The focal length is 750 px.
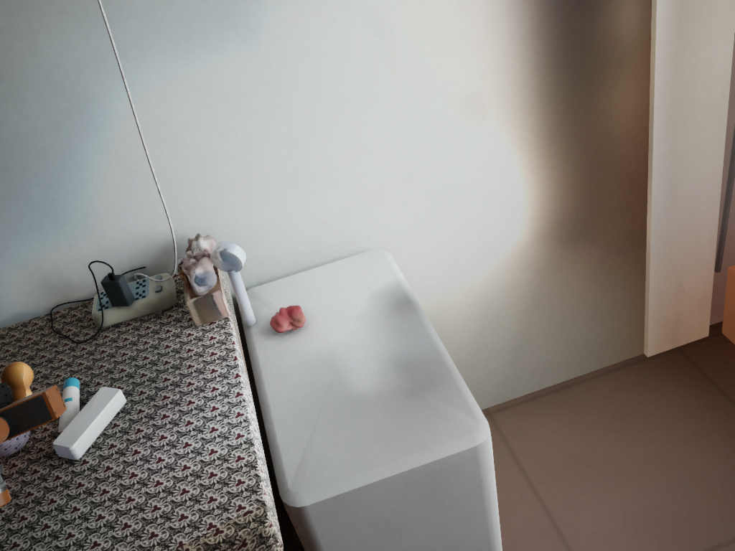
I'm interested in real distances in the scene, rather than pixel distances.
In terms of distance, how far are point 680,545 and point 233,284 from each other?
46.08 inches

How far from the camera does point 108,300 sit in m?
1.575

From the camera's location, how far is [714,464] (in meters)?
1.871

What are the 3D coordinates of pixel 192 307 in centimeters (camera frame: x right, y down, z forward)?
(-34.3, 6.2, 146.8)

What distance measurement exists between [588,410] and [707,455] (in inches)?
12.66

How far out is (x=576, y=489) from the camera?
6.200ft

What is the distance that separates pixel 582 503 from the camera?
1855mm

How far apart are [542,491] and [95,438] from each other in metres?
1.136

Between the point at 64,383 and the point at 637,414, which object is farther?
the point at 637,414

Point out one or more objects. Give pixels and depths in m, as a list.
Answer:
- white round faced gadget [232,259]: 1.499 m
- dark grey charger [114,293]: 1.525 m
- white rectangular case [89,420]: 1.283 m
- pinkish brown ornament [197,250]: 1.545 m

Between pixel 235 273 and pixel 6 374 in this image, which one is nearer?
pixel 6 374

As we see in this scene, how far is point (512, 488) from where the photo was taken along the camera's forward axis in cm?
193.1

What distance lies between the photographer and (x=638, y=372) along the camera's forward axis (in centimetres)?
216.8

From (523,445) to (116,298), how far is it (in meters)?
1.139

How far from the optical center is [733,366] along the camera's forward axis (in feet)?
6.944

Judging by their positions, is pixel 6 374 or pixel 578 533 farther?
pixel 578 533

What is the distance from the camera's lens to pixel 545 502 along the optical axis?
187.7cm

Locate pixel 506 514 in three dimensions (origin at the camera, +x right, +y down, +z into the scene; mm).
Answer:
(346, 596, 1870)
